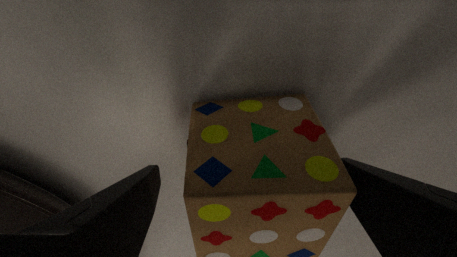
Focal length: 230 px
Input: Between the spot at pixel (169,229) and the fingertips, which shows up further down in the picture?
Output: the spot at pixel (169,229)
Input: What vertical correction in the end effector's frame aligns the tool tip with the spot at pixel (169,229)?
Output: 9.1 cm down
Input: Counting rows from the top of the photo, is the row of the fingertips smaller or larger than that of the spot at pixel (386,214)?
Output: smaller
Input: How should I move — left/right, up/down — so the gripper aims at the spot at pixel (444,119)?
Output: 11.1 cm right and 1.8 cm up
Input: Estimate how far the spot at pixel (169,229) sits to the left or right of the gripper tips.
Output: 5.7 cm left
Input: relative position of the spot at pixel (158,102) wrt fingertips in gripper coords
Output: 4.3 cm left, 3.0 cm up and 1.7 cm forward
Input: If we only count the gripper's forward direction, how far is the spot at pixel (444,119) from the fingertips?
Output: approximately 2.3 cm
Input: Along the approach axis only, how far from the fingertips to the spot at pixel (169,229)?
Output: approximately 6.3 cm
